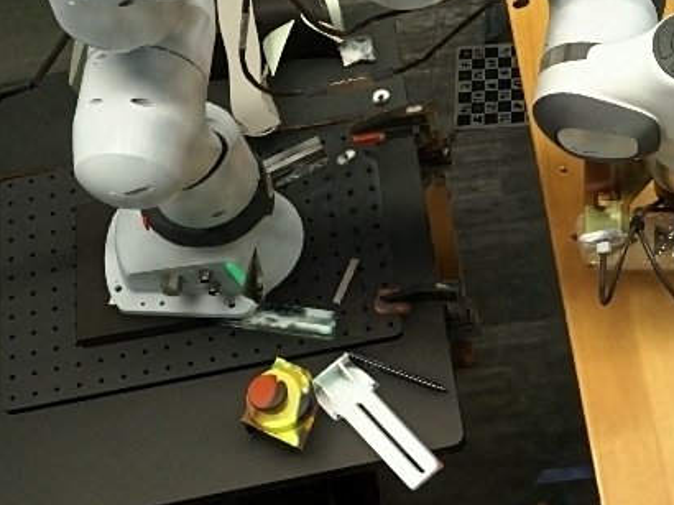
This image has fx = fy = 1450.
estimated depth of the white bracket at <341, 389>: 5 ft
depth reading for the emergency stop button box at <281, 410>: 5 ft
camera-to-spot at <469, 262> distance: 8 ft
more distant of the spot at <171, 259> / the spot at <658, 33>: the spot at <171, 259>
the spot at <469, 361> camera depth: 6 ft
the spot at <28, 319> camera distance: 6 ft
